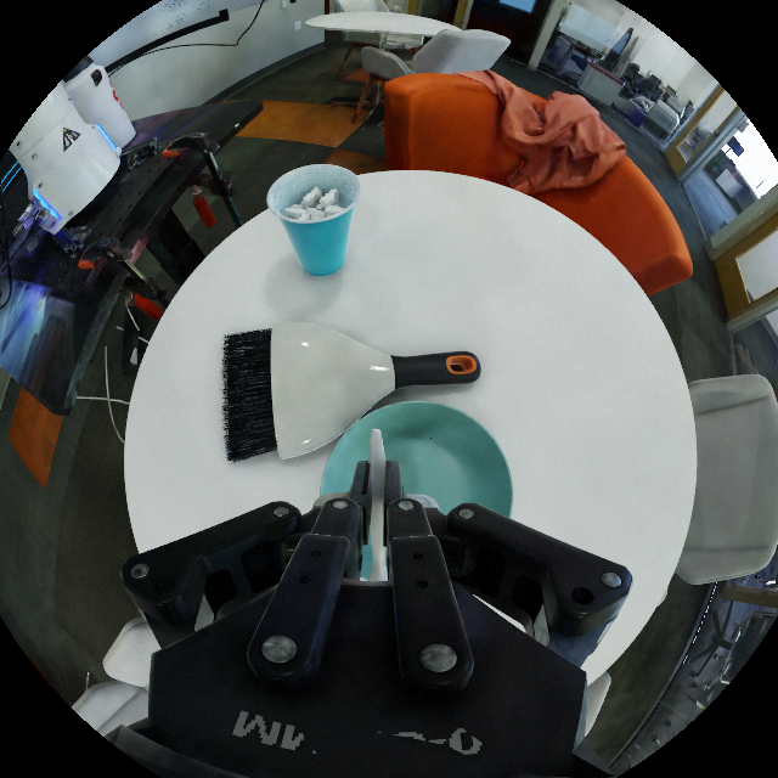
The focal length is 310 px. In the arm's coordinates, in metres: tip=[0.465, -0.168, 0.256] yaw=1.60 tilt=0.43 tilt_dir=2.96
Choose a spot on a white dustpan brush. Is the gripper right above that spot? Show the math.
White dustpan brush: at (314, 392)
Where the gripper would land: (368, 471)
Error right in the picture ~ -0.053 m
Error up in the picture ~ 0.076 m
Picture right, in the arm's axes = (cos(yaw), sin(yaw)) = (cos(1.60), sin(1.60)) = (-0.029, 1.000)
Picture up, in the arm's axes = (-sin(yaw), cos(yaw)) = (-1.000, -0.029)
Move = error right * picture right + error up * picture up = -0.053 * (-0.029, 1.000) + 0.076 * (-1.000, -0.029) = (-0.074, -0.055) m
Target = tip + move = (0.465, -0.168) + (-0.074, -0.055) = (0.391, -0.223) m
Distance to move = sqrt((-0.074)**2 + (-0.055)**2) = 0.092 m
Lined up (within 0.02 m)? 0.092 >= 0.02, so no
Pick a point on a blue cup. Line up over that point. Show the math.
Blue cup: at (326, 236)
Where the gripper would land: (368, 471)
Error right in the picture ~ -0.048 m
Error up in the picture ~ 0.225 m
Picture right, in the arm's axes = (cos(yaw), sin(yaw)) = (cos(1.60), sin(1.60)) = (-0.029, 1.000)
Picture up, in the arm's axes = (-sin(yaw), cos(yaw)) = (-1.000, -0.029)
Move = error right * picture right + error up * picture up = -0.048 * (-0.029, 1.000) + 0.225 * (-1.000, -0.029) = (-0.224, -0.055) m
Target = tip + move = (0.465, -0.168) + (-0.224, -0.055) = (0.241, -0.223) m
Distance to move = sqrt((-0.224)**2 + (-0.055)**2) = 0.231 m
Lined up before moving (within 0.02 m)? 0.231 >= 0.02, so no
